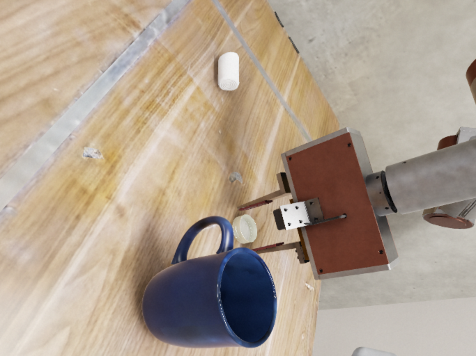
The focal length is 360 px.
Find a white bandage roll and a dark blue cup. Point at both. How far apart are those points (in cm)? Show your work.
White bandage roll: at (226, 75), depth ≈ 52.9 cm
Dark blue cup: at (182, 307), depth ≈ 28.9 cm
Gap across the image ≈ 27.5 cm
Depth gap = 52.9 - 28.9 = 24.0 cm
Total distance = √(gap across the image² + depth gap²) = √(27.5² + 24.0²) = 36.5 cm
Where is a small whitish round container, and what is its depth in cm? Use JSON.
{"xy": [240, 228], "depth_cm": 46.9}
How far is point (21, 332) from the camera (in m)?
0.258
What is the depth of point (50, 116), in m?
0.321
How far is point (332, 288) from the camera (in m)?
1.528
